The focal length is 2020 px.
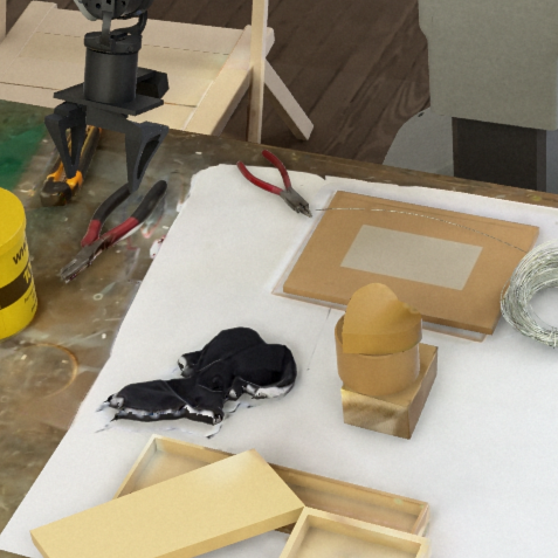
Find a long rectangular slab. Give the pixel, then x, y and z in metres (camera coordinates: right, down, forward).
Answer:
(207,510), at (-0.067, 0.218, 1.896)

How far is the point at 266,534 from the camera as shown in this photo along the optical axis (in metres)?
1.92

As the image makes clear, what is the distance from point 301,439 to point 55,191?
1.576 feet

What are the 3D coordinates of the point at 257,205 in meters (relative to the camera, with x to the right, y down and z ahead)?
(-0.024, -0.083, 2.288)

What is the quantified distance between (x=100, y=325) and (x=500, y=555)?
53.0cm

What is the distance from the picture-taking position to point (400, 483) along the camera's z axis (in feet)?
6.41

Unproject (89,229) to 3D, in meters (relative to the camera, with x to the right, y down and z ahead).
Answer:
(-0.211, -0.055, 2.255)

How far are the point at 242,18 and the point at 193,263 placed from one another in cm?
176.6

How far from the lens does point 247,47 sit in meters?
3.08

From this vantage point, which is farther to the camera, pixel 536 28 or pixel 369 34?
pixel 369 34

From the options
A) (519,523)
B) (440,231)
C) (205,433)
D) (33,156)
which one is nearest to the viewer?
(519,523)

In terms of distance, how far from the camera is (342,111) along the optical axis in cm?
366.7

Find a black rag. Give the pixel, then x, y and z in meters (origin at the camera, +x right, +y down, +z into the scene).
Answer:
[205, 371], at (-0.075, 0.095, 2.067)

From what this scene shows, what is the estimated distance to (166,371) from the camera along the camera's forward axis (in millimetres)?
2099

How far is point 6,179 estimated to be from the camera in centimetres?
236.5

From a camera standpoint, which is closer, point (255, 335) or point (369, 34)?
point (255, 335)

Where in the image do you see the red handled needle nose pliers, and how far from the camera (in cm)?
(295,198), 227.7 cm

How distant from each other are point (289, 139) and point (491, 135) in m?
1.10

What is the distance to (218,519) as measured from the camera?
1.89m

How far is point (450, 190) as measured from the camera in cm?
228.1
